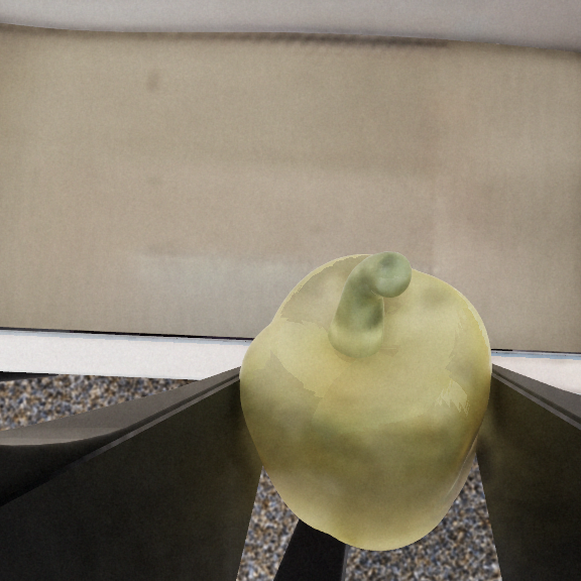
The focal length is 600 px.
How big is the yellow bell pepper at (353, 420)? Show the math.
Actual span ≈ 5.0 cm
Edges: (294, 514), (442, 280)
Span in pixels = sqrt((442 - 294)^2 + (514 - 280)^2) = 277 px
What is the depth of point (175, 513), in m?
0.071
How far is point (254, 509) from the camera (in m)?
0.687
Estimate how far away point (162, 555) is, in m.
0.068
